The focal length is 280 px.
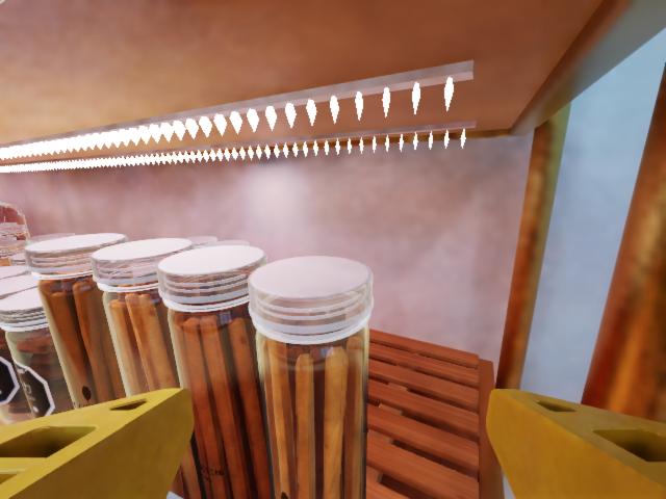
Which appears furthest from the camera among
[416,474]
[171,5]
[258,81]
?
[416,474]

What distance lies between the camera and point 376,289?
465 millimetres

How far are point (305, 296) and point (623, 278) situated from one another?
10.5 centimetres

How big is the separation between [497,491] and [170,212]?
742 mm

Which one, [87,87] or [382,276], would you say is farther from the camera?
[382,276]

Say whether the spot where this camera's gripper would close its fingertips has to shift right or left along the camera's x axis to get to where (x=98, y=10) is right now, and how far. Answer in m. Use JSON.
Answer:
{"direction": "left", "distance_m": 0.071}

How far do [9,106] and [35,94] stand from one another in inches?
2.10

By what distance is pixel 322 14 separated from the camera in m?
0.086

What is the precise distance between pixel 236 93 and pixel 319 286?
133 mm

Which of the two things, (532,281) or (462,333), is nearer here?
(532,281)

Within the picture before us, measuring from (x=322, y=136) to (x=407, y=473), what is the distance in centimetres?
35.2

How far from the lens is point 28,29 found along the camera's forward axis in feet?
0.304

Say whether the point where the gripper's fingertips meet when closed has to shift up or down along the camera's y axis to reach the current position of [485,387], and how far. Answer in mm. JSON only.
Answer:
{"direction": "down", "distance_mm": 134}

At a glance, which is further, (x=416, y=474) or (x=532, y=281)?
(x=532, y=281)

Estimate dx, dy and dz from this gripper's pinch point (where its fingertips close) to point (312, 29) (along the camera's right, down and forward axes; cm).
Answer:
(-0.8, -11.7, 2.3)

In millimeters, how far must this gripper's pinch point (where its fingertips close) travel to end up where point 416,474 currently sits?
230

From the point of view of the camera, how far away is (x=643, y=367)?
0.087 meters

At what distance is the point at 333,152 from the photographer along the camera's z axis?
0.442 m

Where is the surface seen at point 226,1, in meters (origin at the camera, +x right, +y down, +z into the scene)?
(-0.031, -0.071, 0.079)

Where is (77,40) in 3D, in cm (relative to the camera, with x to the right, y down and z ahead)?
(-9.2, -7.6, 10.0)

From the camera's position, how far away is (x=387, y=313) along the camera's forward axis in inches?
18.36

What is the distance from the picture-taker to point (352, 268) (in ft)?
0.422

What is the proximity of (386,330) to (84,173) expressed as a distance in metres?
0.936

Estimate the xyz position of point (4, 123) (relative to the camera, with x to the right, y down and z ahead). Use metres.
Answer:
(-0.287, -0.110, 0.242)

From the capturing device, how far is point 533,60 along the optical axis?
4.92 inches

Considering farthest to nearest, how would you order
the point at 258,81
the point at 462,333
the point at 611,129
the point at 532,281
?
the point at 462,333
the point at 611,129
the point at 532,281
the point at 258,81

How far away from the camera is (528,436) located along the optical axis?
5.9 cm
